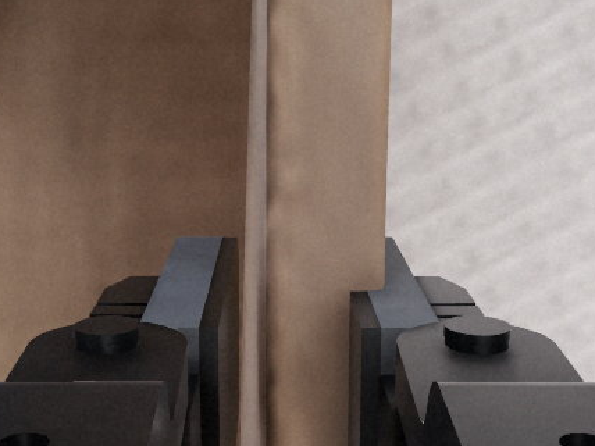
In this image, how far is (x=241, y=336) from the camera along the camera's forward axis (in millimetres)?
220

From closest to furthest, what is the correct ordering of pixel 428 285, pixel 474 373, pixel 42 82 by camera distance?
1. pixel 474 373
2. pixel 428 285
3. pixel 42 82

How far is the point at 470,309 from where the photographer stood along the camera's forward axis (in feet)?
0.366

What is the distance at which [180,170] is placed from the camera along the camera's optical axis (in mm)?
213

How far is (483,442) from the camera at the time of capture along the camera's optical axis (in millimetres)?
55

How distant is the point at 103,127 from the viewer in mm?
211

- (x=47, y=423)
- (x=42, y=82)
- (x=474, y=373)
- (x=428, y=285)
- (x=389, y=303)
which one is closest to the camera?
(x=47, y=423)

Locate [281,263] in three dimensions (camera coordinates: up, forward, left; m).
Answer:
(-0.004, 0.103, 0.001)

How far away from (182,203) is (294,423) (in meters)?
0.113

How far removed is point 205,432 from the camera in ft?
0.308

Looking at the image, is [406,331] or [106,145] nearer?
[406,331]

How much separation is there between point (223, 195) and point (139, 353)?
0.436 feet

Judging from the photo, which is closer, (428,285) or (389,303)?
(389,303)

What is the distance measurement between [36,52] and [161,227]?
0.040m

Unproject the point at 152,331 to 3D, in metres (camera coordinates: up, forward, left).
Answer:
(-0.008, 0.088, 0.011)

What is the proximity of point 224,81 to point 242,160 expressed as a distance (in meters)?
0.015

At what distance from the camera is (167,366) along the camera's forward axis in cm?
8.0

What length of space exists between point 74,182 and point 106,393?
0.514 ft

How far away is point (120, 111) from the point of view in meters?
0.211

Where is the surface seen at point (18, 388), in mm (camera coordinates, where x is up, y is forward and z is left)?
(-9, 61, 15)

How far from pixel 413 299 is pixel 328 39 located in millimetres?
24

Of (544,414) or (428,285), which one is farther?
(428,285)

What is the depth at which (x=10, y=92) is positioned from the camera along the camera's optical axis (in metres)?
0.209
